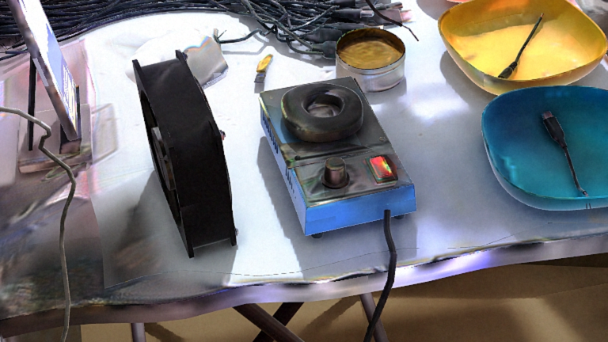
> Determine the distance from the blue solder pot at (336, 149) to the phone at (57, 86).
0.238 metres
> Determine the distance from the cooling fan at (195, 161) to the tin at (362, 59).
0.286 metres
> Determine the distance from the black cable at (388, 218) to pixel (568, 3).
0.349 metres
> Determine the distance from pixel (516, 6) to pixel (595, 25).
0.089 metres
